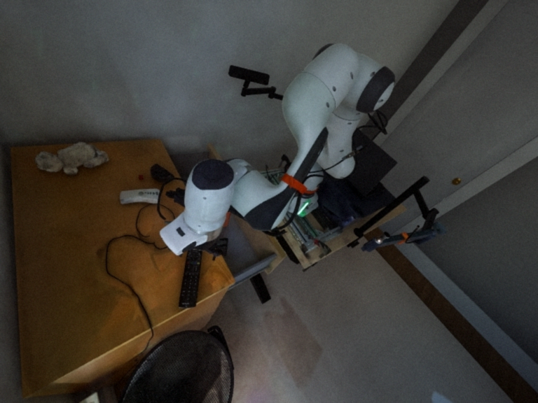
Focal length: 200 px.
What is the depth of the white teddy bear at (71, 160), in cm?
68.3
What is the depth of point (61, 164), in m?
0.711
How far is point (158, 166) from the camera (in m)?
0.857
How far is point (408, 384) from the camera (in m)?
1.418
